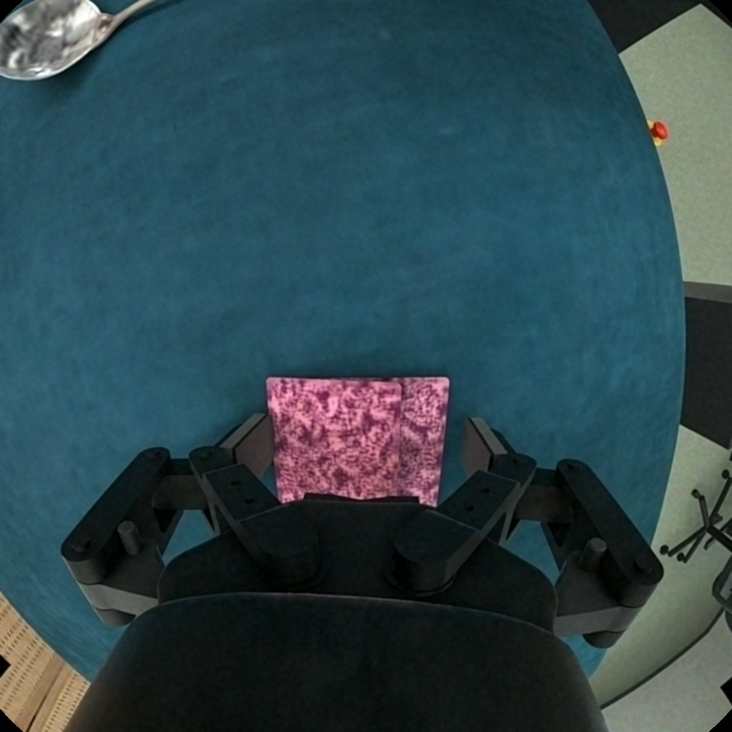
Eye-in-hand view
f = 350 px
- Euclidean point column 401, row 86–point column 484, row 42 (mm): 59
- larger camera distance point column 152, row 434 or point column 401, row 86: point column 152, row 434
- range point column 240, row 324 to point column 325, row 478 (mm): 78
